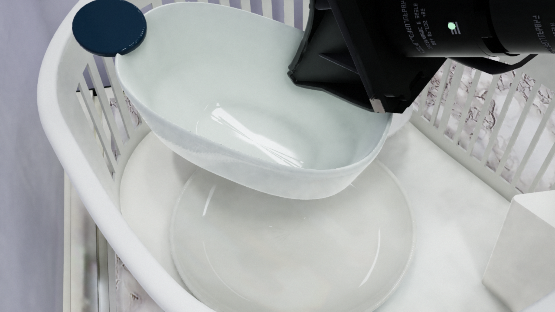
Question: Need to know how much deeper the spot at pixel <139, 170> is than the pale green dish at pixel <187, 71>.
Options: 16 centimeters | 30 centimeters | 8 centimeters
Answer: 16 centimeters

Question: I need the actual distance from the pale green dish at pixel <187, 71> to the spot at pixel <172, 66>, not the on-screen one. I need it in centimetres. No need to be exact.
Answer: 1 centimeter.

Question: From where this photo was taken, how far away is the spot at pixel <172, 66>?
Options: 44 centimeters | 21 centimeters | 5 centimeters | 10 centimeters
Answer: 44 centimeters

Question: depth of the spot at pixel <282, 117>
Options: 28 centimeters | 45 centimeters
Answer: 45 centimeters

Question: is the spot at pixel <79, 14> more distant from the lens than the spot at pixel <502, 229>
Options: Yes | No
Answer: No

